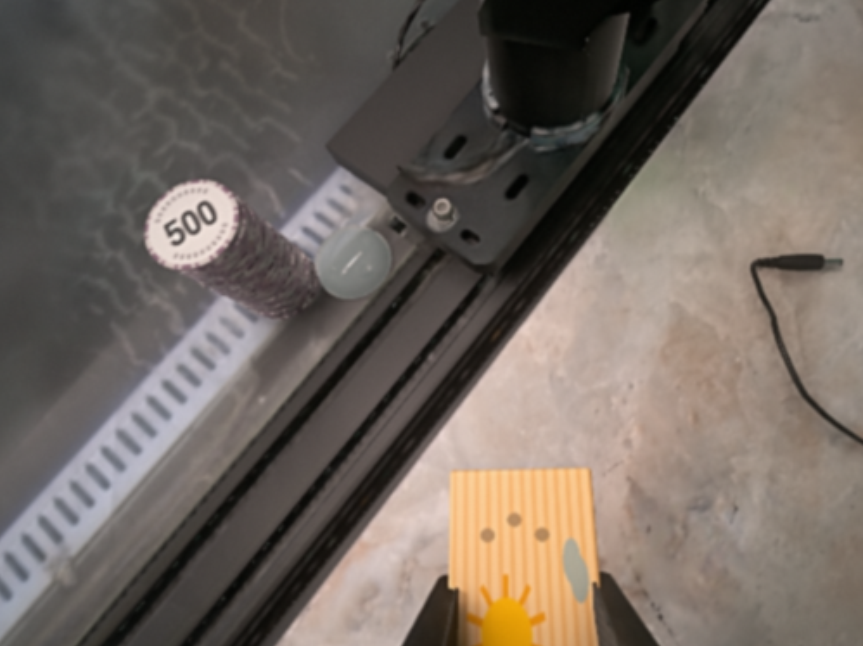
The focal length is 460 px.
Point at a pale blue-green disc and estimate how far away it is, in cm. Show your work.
Position in the image: (355, 263)
Edges: (325, 289), (379, 235)
Size in pixels = √((379 − 325)² + (289 − 235)²) = 76 px
Real size ≈ 4.0 cm
Depth = focal length × real size ÷ size in pixels = 460 × 4.0 ÷ 76 = 24.2 cm
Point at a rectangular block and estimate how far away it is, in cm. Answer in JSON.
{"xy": [535, 641], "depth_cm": 8.3}
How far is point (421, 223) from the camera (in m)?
0.225
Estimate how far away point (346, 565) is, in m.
0.218
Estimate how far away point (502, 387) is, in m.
0.232
